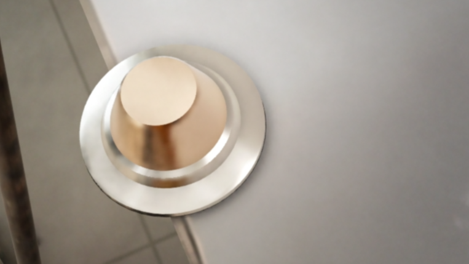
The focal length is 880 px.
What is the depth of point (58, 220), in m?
1.003
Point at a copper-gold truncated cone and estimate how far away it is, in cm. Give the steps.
Location: (155, 157)
Opposite edges: (86, 165), (260, 96)
Span in pixels = √((260 - 86)² + (165 - 96)²) = 187 px
Real span ≈ 4.5 cm
Distance = focal length · real span / span in pixels = 880 · 4.5 / 187 = 21.2 cm
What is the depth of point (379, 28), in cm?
21.9
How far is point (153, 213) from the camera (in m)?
0.203
